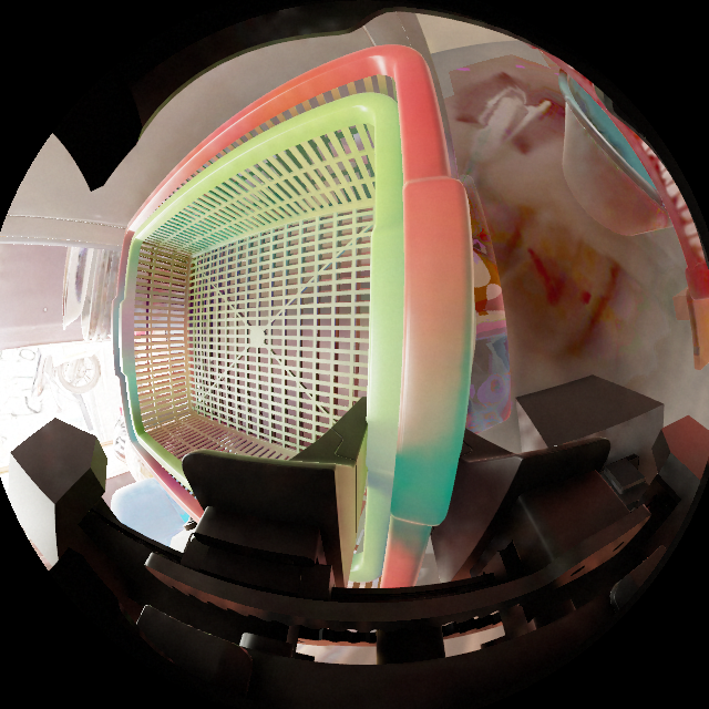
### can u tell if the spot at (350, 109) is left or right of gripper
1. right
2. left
2.

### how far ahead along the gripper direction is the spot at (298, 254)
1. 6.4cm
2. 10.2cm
2.

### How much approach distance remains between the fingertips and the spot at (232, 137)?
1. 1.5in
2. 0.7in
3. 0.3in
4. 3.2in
1.

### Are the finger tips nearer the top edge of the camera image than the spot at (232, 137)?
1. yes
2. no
2.

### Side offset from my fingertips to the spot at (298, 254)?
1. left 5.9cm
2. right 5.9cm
1.

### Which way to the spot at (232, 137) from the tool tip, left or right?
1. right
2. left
2.

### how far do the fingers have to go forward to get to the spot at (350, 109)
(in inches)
0.4in

